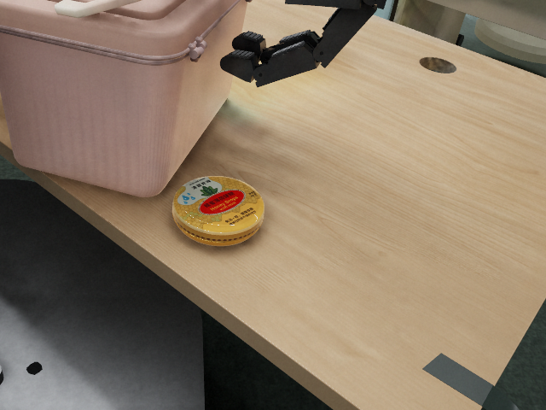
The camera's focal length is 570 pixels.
(1) Depth to the round gold candy tin at pixel <229, 212>, please.
Solution: Looks like 429 mm.
(2) From the camera's point of view, how much farther is the spot at pixel <515, 169> than the spot at pixel <527, 265>?
Solution: Depth difference is 113 mm.
(3) How far is the spot at pixel <293, 38> from where the picture was taken?
Solution: Approximately 472 mm.
(4) Does the spot at pixel <103, 165> sit beyond the 300 mm mark from the camera? True or false?
Solution: True.
(5) How far would I have to move to get from the spot at pixel <440, 263> to the round gold candy tin at pixel <229, 212> in a straight line?
Solution: Somewhere around 170 mm.
